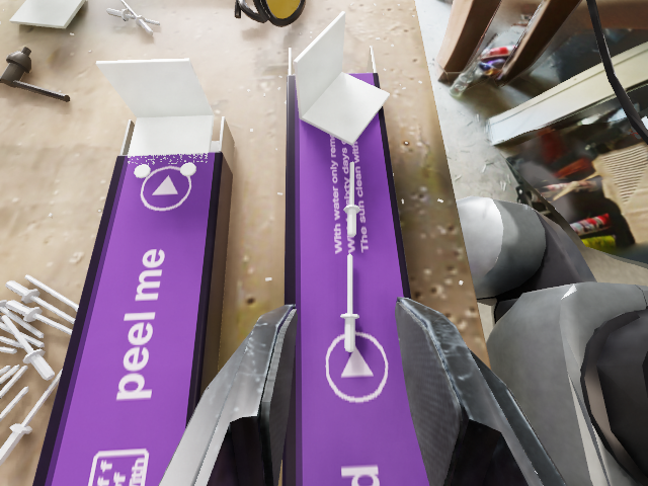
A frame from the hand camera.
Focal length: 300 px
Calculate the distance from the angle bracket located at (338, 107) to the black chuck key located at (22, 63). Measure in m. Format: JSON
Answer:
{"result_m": 0.22}
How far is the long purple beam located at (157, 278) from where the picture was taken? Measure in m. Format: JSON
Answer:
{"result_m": 0.13}
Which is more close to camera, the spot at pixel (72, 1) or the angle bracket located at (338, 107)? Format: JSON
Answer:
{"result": "angle bracket located at (338, 107)"}
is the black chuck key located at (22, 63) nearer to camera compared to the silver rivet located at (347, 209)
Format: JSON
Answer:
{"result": false}
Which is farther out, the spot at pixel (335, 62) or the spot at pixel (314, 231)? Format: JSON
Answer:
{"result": "spot at pixel (335, 62)"}
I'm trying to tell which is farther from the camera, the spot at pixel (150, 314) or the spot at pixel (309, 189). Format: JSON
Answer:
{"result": "spot at pixel (309, 189)"}
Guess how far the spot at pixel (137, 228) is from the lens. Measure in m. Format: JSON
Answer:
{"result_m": 0.14}
